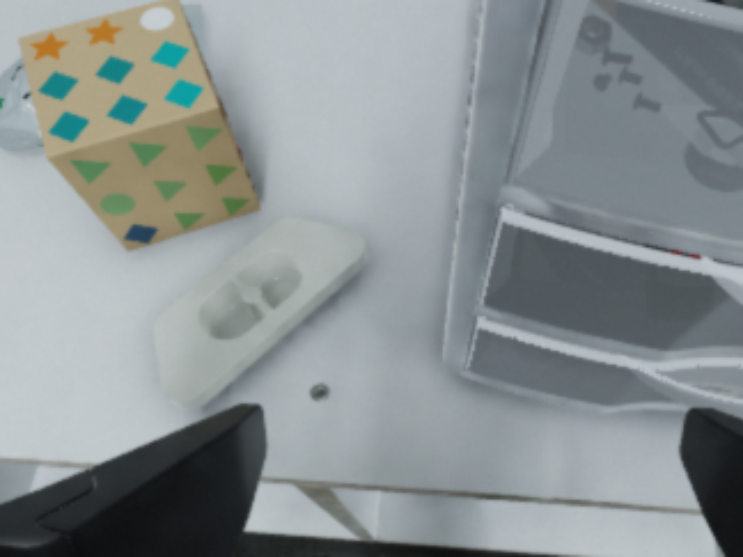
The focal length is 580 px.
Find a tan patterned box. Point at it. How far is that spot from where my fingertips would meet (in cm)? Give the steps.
Where the fingertips would meet: at (474, 434), depth ≈ 11.1 cm
Tan patterned box: at (90, 90), depth ≈ 19.7 cm
Forward = object depth - fingertip depth = 19.7 - 11.1 = 8.6 cm
Right of the fingertips ≈ -12.4 cm
Down from the fingertips ≈ -10.5 cm
Total distance = √(forward² + right² + down²) = √(8.6² + (-12.4)² + (-10.5)²) = 18.4 cm
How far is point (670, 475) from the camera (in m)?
0.21
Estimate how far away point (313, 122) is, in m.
0.27
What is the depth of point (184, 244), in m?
0.24
